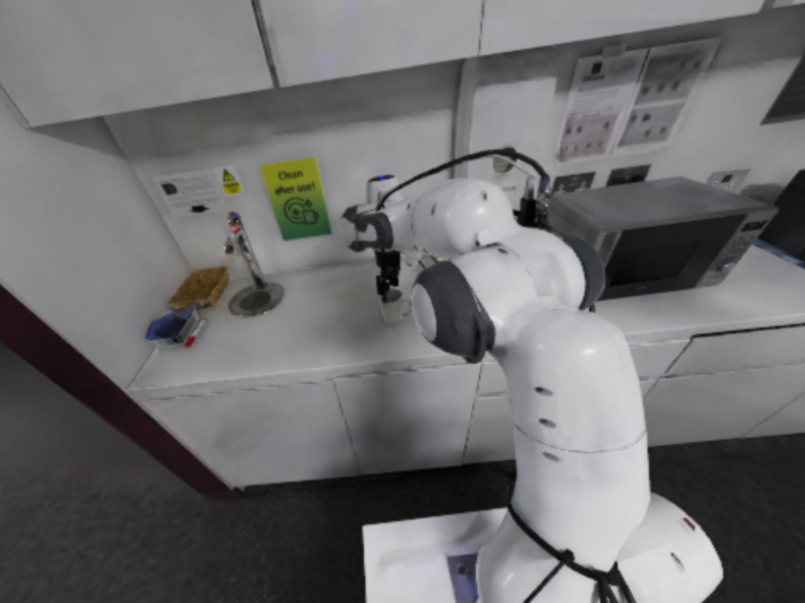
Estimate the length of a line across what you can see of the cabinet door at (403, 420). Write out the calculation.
Physical size ≈ 44.4 cm
Endpoints: (348, 426), (470, 413)
Size in pixels = √((470 − 348)² + (426 − 413)²) = 123 px
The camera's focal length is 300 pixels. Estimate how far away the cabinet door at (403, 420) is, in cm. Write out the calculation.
Depth = focal length × physical size / size in pixels = 300 × 44.4 / 123 = 108.3 cm
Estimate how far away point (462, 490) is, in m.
1.380
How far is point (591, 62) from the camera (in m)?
0.891
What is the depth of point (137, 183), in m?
1.038
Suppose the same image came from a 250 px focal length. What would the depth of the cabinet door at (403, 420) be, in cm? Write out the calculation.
Depth = focal length × physical size / size in pixels = 250 × 44.4 / 123 = 90.2 cm
